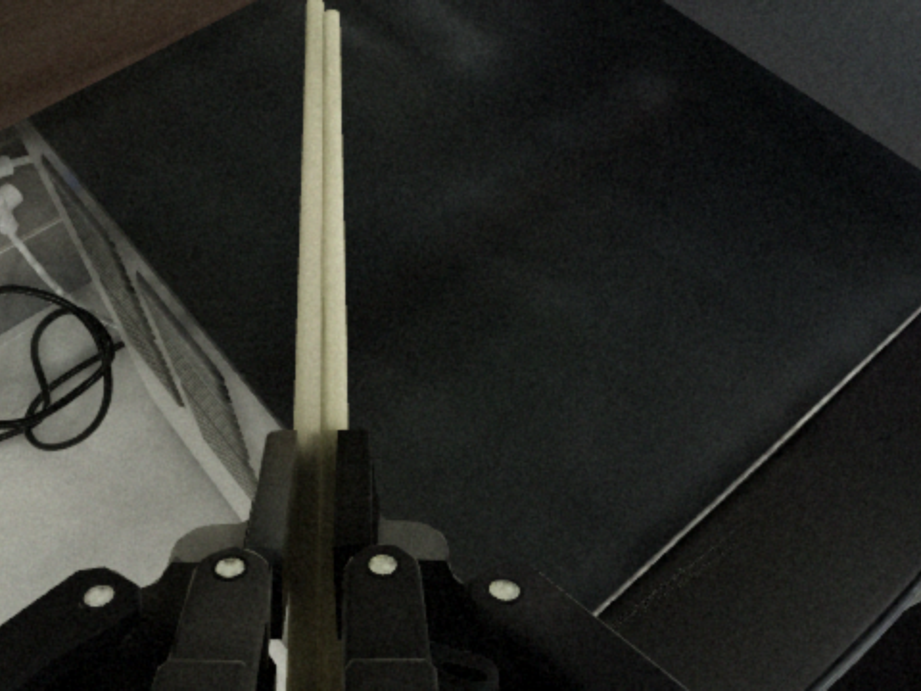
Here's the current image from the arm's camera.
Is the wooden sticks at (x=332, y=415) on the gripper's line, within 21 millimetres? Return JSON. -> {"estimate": true}
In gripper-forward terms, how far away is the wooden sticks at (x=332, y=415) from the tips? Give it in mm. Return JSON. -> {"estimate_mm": 6}
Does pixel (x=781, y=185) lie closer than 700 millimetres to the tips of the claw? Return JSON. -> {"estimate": true}
